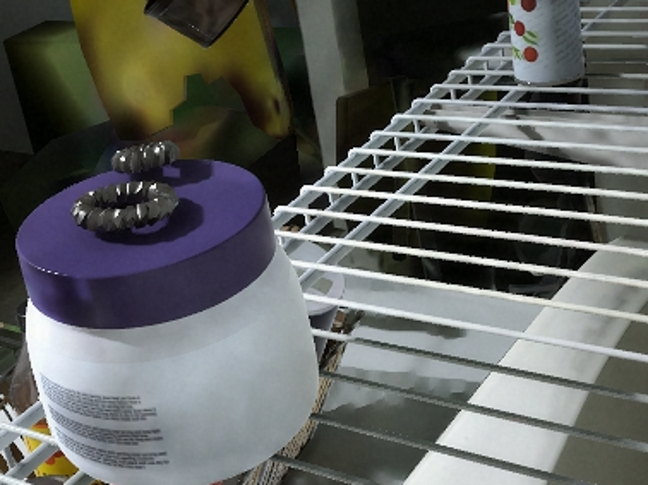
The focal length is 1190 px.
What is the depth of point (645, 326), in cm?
75.0
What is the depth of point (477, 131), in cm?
66.0
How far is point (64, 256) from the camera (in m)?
0.395
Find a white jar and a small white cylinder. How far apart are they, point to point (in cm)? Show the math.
White jar: at (174, 427), depth ~ 39.3 cm
Small white cylinder: at (552, 23), depth ~ 67.6 cm
Offset in the image plane ~ 26.9 cm
Depth offset = 67.6 - 39.3 = 28.3 cm
Distance = sqrt(offset in the image plane**2 + depth offset**2) = sqrt(26.9**2 + 28.3**2) = 39.0 cm
